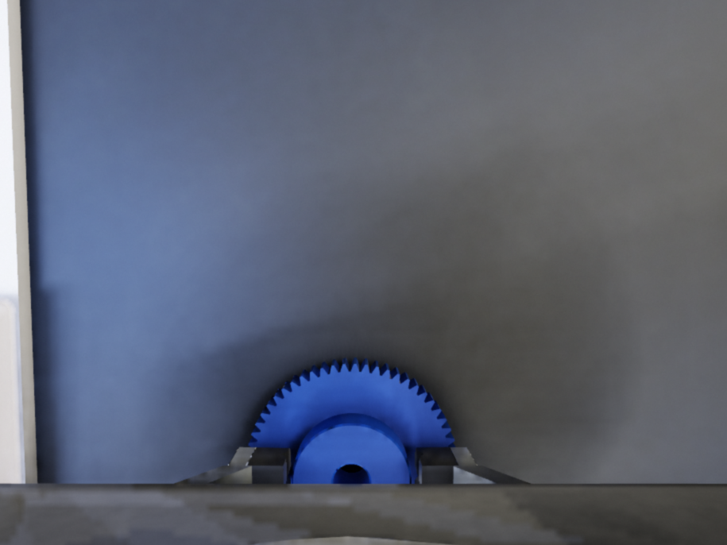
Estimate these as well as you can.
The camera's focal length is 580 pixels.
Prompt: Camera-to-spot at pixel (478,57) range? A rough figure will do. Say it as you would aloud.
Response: Seventeen centimetres.

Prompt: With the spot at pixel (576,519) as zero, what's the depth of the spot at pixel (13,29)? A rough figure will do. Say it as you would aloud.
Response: Seven centimetres.

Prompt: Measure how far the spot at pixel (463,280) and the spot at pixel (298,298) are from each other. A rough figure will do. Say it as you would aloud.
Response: Five centimetres.

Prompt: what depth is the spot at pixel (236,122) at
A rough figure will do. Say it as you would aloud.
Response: Seventeen centimetres.

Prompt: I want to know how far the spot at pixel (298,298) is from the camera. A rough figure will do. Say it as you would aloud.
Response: Eighteen centimetres.

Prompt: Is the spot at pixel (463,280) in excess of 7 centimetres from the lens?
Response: Yep.

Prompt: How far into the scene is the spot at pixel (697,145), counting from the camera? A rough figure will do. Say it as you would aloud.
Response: Eighteen centimetres.

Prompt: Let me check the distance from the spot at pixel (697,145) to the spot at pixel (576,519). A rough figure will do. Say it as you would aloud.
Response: Thirteen centimetres.

